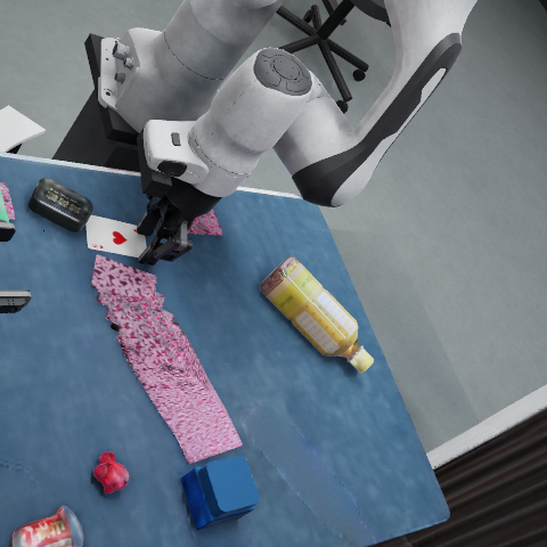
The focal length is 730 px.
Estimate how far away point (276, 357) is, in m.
1.050
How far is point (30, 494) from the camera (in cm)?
73.2
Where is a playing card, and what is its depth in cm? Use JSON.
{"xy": [103, 237], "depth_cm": 97.2}
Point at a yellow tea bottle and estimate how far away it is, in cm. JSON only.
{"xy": [333, 342], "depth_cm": 108.2}
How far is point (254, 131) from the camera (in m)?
0.808
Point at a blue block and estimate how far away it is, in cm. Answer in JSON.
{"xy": [234, 494], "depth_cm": 81.5}
